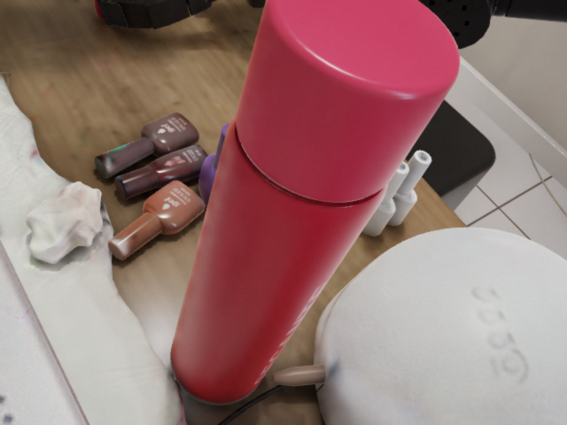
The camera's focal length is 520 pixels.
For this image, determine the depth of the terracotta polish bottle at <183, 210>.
36.5 centimetres
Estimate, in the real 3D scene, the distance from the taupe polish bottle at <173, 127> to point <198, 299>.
20.8 centimetres
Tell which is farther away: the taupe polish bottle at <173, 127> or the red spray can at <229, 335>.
the taupe polish bottle
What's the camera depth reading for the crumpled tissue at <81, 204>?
33.2 centimetres
